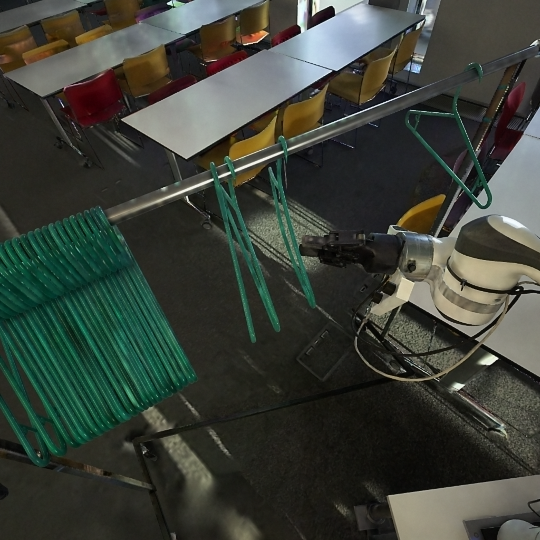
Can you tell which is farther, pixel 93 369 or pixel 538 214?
pixel 538 214

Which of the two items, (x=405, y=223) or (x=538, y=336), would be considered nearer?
(x=538, y=336)

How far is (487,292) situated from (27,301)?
0.668m

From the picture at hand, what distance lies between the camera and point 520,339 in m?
1.238

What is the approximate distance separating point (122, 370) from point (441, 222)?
3.534ft

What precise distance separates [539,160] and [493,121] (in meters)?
1.379

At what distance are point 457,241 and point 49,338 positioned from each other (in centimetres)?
63.8

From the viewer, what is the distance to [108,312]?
0.534 m

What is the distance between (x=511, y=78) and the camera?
2.543ft

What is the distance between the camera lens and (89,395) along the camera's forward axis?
0.497 meters

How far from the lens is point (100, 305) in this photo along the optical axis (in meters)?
0.535

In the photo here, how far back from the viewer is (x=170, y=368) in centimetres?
52.4

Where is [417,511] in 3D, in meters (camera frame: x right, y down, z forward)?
(0.416, 0.680, 0.939)

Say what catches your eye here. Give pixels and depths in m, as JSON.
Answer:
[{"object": "clothes rack", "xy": [67, 467], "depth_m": 0.922}, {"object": "green coat hanger", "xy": [310, 297], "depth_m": 0.586}]

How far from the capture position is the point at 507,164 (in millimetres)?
1853

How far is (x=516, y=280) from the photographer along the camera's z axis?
1.561ft

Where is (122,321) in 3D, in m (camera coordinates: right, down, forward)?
(-0.236, 0.082, 0.534)

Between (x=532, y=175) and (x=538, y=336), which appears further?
(x=532, y=175)
